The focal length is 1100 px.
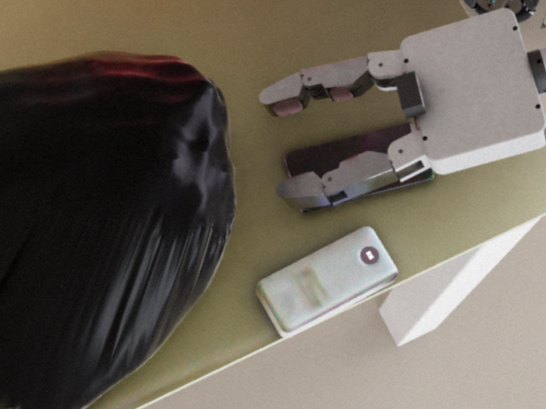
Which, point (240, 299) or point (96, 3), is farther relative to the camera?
point (96, 3)

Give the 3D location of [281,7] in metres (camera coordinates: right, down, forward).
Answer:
(0.010, -0.241, 1.347)

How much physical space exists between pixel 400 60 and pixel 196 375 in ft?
1.337

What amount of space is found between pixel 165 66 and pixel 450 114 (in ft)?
0.991

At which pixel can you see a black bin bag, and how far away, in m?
(110, 168), 1.048 m

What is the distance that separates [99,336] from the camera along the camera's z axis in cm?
109.3

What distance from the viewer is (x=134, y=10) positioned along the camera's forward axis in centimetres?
133.3

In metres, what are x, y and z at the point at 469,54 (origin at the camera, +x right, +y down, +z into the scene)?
(0.209, -0.160, 1.174)

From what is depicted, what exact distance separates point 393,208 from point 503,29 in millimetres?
238

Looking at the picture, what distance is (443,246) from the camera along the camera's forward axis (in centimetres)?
125.7

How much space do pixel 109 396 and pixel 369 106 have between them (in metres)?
0.455

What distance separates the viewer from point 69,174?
1.046 metres

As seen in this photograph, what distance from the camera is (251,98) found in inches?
51.32

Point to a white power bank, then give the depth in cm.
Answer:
[289, 303], 119.6 cm

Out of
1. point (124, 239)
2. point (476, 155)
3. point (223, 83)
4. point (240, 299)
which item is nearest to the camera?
point (124, 239)

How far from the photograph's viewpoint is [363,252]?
1.221 metres

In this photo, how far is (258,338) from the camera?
1206 millimetres

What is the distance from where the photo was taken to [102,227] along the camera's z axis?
3.434 ft

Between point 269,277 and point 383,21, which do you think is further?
point 383,21
